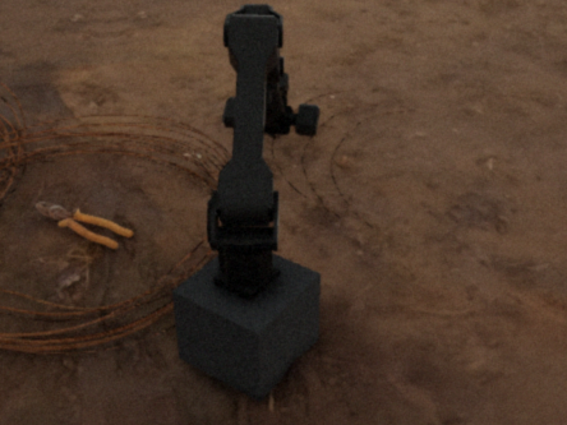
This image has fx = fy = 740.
Q1. Given 2 m, is the yellow handled pliers @ (47,209) nearer the camera than that?
A1. Yes

Q2. Given 0.8 m, is the point at (460,158) nearer the camera than that?
A2. No

Q3. Given 2 m, is the point at (68,341) nearer the camera than that?
A3. Yes

